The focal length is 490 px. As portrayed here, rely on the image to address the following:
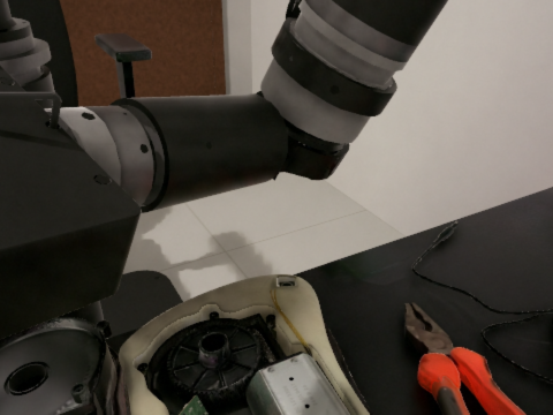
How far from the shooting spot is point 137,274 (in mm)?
1183

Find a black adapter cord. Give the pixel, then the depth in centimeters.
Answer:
(454, 226), 56.9 centimeters

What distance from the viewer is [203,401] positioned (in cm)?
32.1

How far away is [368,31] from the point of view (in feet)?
0.79

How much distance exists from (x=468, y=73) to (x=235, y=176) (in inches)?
62.41

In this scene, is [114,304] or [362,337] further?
[114,304]

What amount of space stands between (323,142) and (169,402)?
20.1 centimetres

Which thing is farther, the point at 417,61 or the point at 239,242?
the point at 239,242

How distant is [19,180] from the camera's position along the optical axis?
0.501ft

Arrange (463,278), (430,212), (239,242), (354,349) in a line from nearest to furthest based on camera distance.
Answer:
(354,349), (463,278), (430,212), (239,242)

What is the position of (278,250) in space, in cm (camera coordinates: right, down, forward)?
(0.9, 17.7, 199.8)

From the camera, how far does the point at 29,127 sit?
6.96 inches

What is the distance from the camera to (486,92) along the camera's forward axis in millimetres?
1563

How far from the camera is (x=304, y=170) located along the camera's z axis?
0.29 metres

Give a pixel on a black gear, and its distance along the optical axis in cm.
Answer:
(203,353), 33.3 cm

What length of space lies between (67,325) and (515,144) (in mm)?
1500

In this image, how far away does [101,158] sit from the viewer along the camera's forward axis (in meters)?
0.18

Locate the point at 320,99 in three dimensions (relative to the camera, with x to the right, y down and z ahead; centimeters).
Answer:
(2.4, -5.9, 26.3)

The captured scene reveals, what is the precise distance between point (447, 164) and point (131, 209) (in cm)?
177.3

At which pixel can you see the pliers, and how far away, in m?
[444,387], 0.348 m
